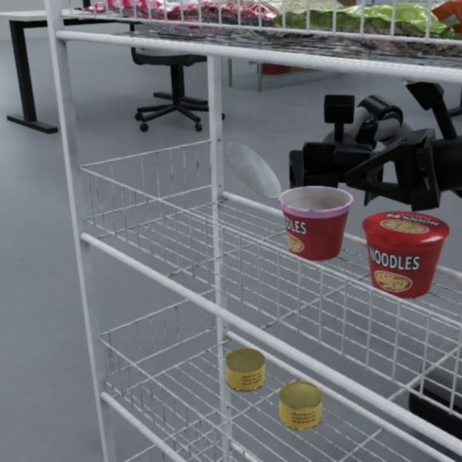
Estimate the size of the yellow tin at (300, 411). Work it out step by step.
Actual size ~ 7.4 cm
Edge pixels: (300, 381), (300, 431)
Apparent size = 431 - 381 = 50 px
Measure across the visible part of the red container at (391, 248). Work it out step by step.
Actual size ~ 8.0 cm
Edge pixels: (366, 240), (437, 264)
Apparent size = sqrt((437 - 366)**2 + (264 - 240)**2) = 75 px
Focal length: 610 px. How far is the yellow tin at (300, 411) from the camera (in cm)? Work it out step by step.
Depth = focal length * actual size / apparent size = 610 * 7.4 / 50 = 90.3 cm
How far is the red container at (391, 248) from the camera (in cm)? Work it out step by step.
Depth = focal length * actual size / apparent size = 610 * 8.0 / 75 = 65.1 cm
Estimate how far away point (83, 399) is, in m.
1.461
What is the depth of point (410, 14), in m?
0.450
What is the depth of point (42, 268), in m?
2.142
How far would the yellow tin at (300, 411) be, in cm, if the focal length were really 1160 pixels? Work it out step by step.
Depth = focal length * actual size / apparent size = 1160 * 7.4 / 50 = 171.7 cm
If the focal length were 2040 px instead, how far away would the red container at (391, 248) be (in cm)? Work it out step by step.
Depth = focal length * actual size / apparent size = 2040 * 8.0 / 75 = 217.6 cm
